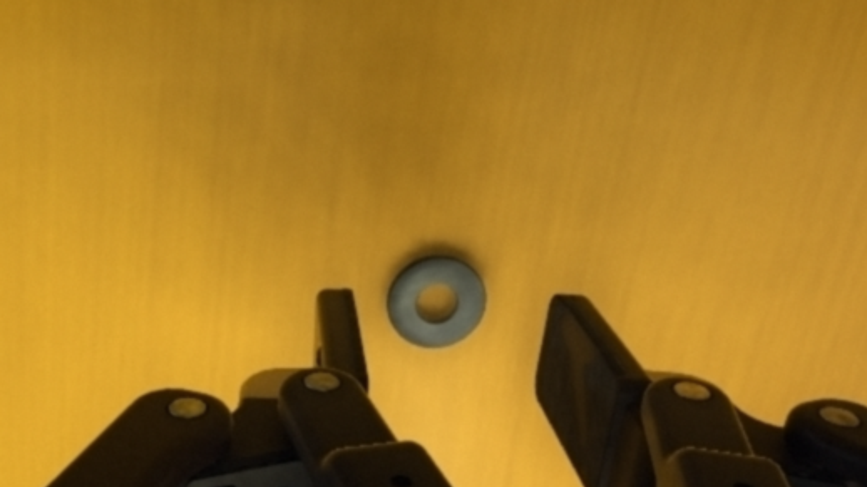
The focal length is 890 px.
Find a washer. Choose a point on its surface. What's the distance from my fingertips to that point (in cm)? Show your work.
Where the fingertips would meet: at (444, 335), depth: about 17.1 cm
Washer: at (469, 300), depth: about 18.1 cm
Forward = object depth - fingertip depth = 18.1 - 17.1 = 1.0 cm
Right of the fingertips: about 0.7 cm
Down from the fingertips: about -0.8 cm
Distance = sqrt(forward^2 + right^2 + down^2) = sqrt(1.0^2 + 0.7^2 + (-0.8)^2) = 1.5 cm
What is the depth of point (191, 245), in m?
0.177
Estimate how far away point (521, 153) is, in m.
0.170
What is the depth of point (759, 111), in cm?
16.8
